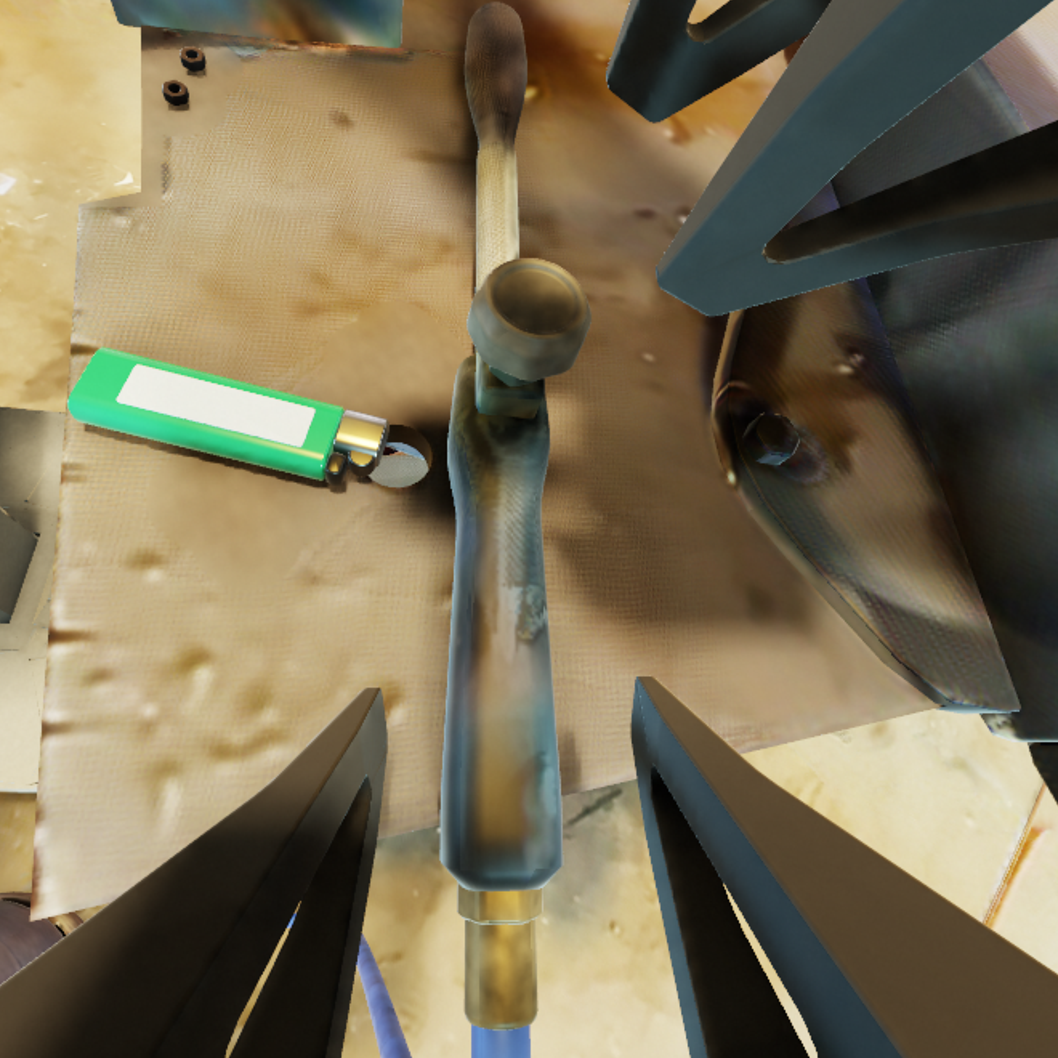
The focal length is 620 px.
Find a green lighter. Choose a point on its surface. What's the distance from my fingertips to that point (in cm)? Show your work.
Where the fingertips would meet: pixel (507, 711), depth ~ 11.2 cm
Green lighter: pixel (233, 430), depth ~ 16.6 cm
Forward = object depth - fingertip depth = 16.6 - 11.2 = 5.4 cm
Right of the fingertips ~ -7.2 cm
Down from the fingertips ~ -5.7 cm
Straight-line distance = sqrt(forward**2 + right**2 + down**2) = sqrt(5.4**2 + (-7.2)**2 + (-5.7)**2) = 10.7 cm
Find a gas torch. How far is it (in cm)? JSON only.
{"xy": [481, 800], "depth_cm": 12.4}
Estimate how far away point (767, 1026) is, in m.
0.078
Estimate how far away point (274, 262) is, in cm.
20.7
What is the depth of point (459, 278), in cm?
21.8
